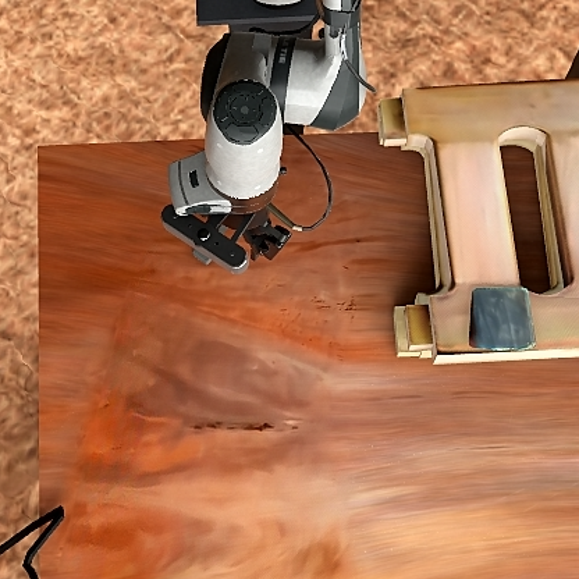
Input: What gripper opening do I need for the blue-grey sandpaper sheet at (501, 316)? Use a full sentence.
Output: The blue-grey sandpaper sheet at (501, 316) is roughly 0.08 metres across.
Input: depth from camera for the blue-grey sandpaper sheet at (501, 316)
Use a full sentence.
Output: From the look of it, the blue-grey sandpaper sheet at (501, 316) is 1.55 metres from the camera.
